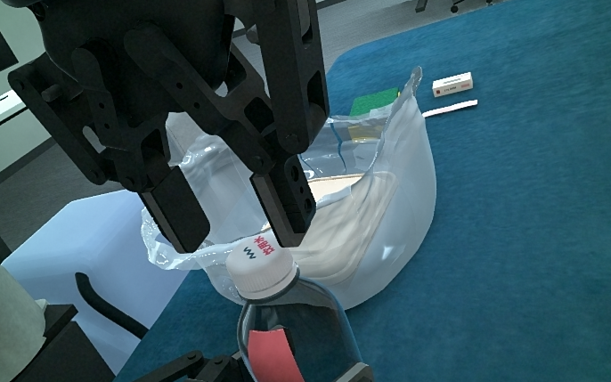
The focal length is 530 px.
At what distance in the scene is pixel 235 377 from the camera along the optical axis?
0.953 feet

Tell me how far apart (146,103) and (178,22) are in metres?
0.039

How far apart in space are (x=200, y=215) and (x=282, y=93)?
10.0cm

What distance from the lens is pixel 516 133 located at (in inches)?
24.69

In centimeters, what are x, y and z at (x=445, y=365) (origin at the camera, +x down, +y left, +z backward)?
(12.3, -9.9, -38.0)

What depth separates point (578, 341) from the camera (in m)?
0.359

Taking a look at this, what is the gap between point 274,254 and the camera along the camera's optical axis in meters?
0.243

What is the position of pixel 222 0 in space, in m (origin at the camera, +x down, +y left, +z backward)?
(-0.063, 0.027, -0.174)

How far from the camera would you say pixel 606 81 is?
656 mm

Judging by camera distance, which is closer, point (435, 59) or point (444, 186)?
point (444, 186)

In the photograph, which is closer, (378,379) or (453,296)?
(378,379)

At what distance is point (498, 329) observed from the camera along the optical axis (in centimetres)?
39.1

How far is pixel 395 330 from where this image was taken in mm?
426

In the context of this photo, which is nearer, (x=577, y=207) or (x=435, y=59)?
(x=577, y=207)

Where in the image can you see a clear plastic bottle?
[307,347]

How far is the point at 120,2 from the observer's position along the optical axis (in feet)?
0.592

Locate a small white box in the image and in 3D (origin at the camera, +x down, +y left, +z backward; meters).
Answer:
(460, 82), at (-0.160, -0.227, -0.785)

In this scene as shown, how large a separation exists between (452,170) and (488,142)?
0.212ft

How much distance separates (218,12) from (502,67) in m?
0.732
